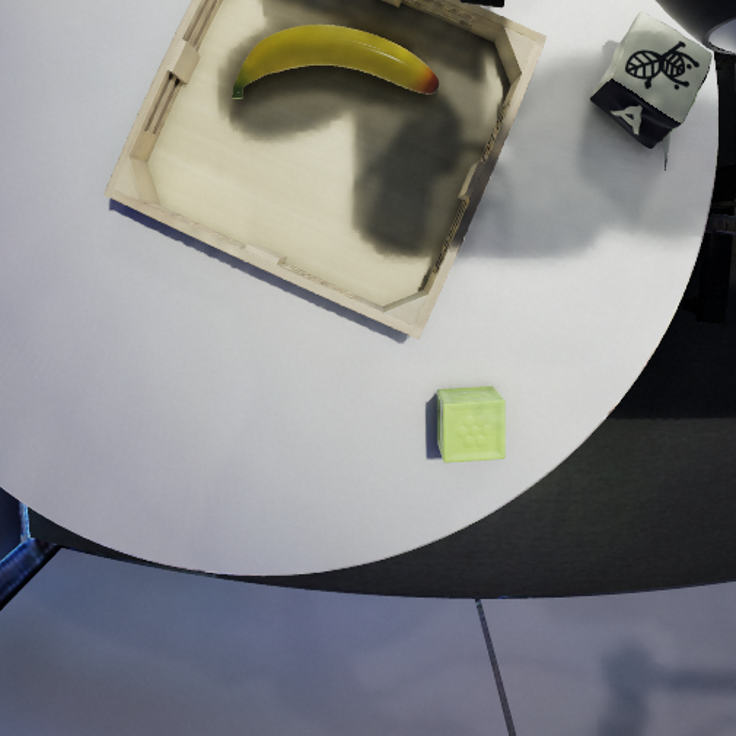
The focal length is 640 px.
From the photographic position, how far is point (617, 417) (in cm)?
137.2

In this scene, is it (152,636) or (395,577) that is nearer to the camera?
(152,636)

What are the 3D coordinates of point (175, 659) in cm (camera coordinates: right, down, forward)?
(-35.5, 57.7, 112.3)

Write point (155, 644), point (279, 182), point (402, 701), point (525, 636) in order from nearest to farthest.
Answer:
point (279, 182) → point (402, 701) → point (155, 644) → point (525, 636)

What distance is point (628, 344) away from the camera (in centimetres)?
58.4

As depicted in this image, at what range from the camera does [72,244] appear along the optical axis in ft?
1.87

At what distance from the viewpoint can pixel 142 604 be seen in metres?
1.28

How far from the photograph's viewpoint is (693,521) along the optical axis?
143.0 centimetres

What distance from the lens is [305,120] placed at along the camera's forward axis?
0.54 m

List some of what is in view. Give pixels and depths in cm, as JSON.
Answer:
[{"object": "yellow banana", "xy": [321, 47], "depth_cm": 49.2}, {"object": "light green cube", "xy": [474, 417], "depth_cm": 54.4}]

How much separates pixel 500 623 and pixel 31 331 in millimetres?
1155

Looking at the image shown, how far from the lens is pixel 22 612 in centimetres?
114.8

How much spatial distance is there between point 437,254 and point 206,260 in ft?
0.70

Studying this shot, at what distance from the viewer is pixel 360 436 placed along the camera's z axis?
0.60 metres

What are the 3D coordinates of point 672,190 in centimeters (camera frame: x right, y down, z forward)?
(29.6, -15.9, 55.3)

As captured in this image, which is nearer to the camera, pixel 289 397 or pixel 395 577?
pixel 289 397

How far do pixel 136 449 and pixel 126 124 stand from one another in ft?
1.05

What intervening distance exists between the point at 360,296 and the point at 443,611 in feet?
3.43
